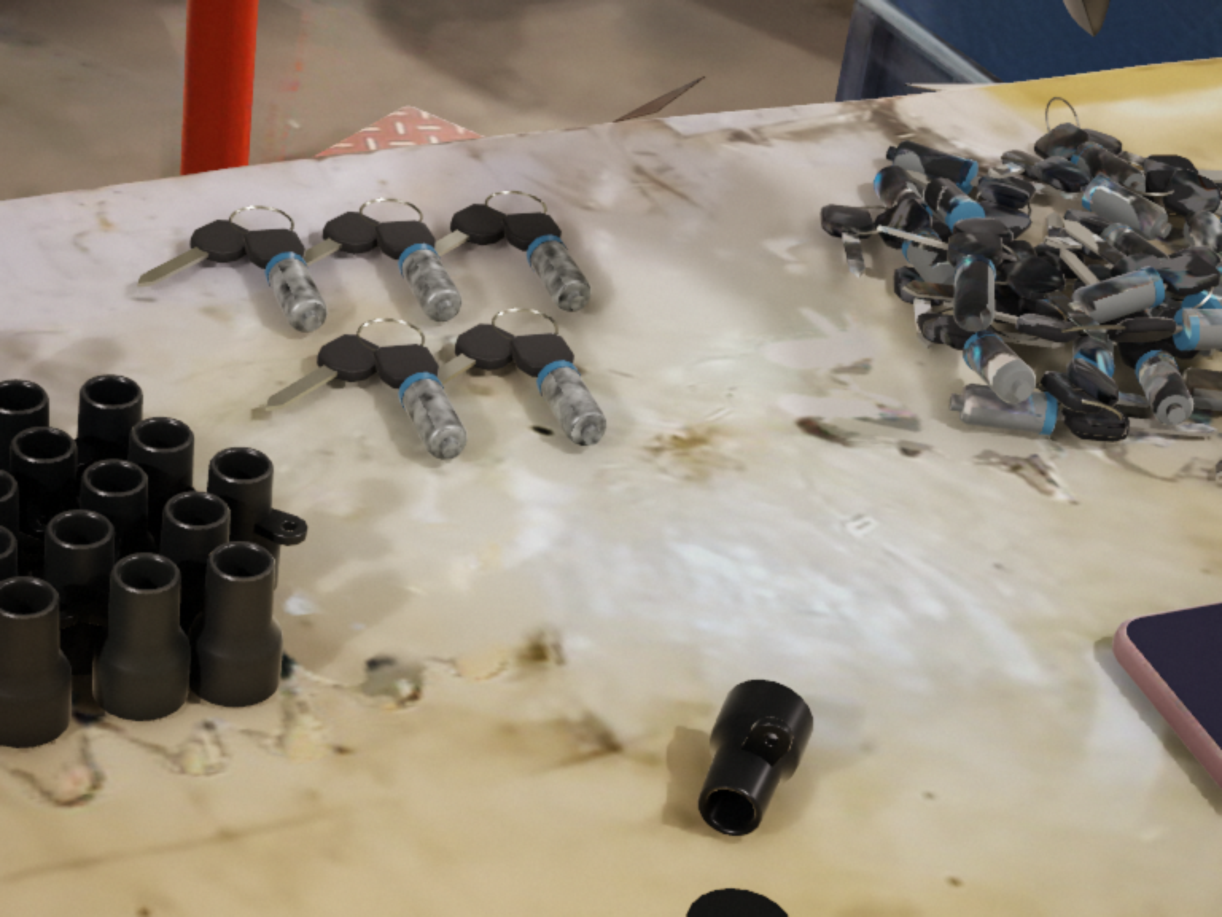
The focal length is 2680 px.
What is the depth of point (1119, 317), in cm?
95.7
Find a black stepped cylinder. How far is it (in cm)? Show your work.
Position in the image: (147, 599)
Endpoints: (117, 562), (158, 719)
Apparent span = sqrt((158 - 117)**2 + (719 - 562)**2) = 162 px
Physical span ~ 4.6 cm
Depth = focal length * physical span / apparent span = 2680 * 4.6 / 162 = 76.1 cm
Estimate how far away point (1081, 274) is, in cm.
98.3
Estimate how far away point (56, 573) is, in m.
0.73
